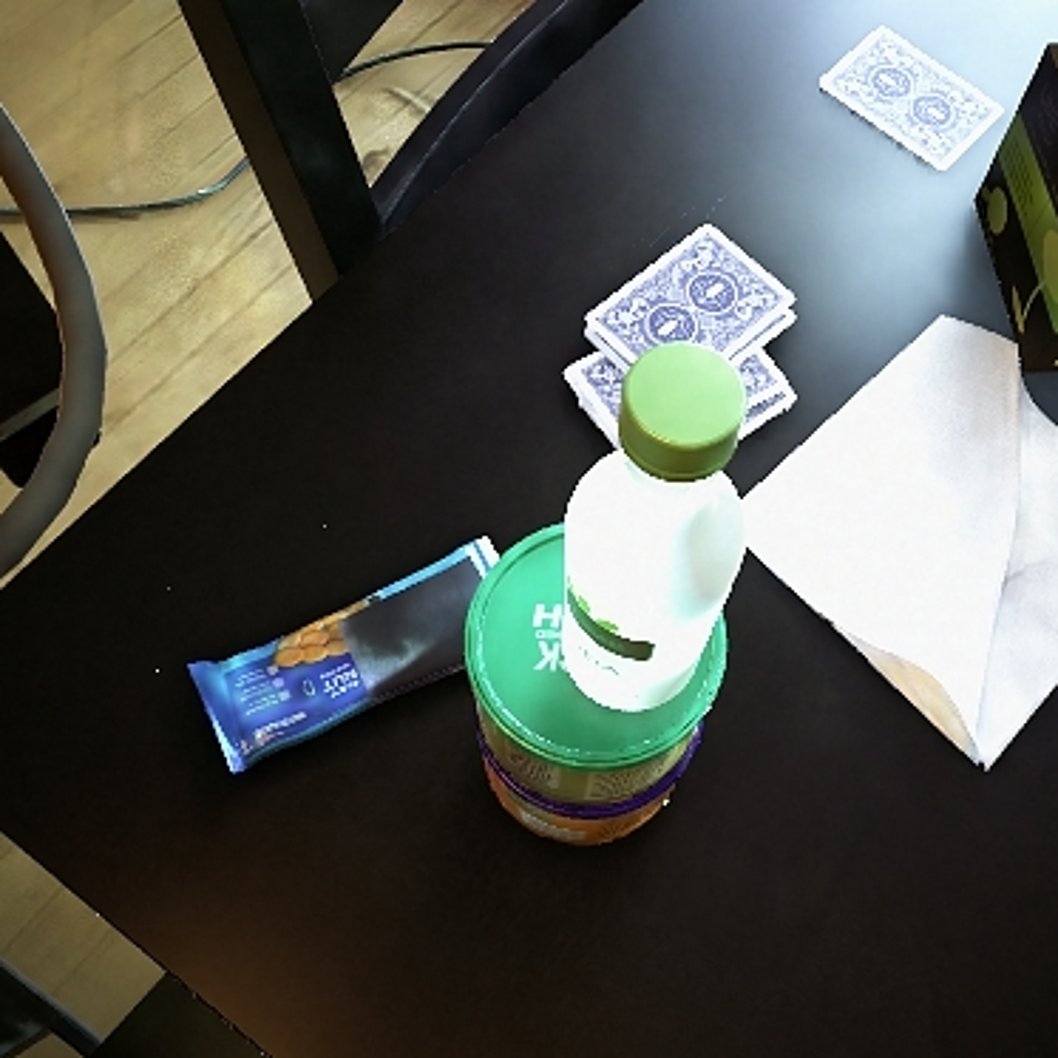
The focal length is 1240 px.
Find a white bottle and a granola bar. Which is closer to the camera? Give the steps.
White bottle: at (639, 611), depth ≈ 31.2 cm
Granola bar: at (421, 636), depth ≈ 52.2 cm
Depths: 31.2 < 52.2
Closer: white bottle
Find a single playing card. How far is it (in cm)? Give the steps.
Location: (889, 92)
Opposite edges: (850, 54), (975, 141)
Span in the image = √((975 − 850)² + (141 − 54)²) = 152 px
True span ≈ 8.8 cm
Depth = focal length × true span / span in the image = 1240 × 8.8 / 152 = 71.8 cm
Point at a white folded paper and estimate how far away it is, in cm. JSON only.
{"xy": [1031, 529], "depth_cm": 58.1}
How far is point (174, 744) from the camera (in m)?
0.505
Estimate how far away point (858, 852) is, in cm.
51.7
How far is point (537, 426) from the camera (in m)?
0.584
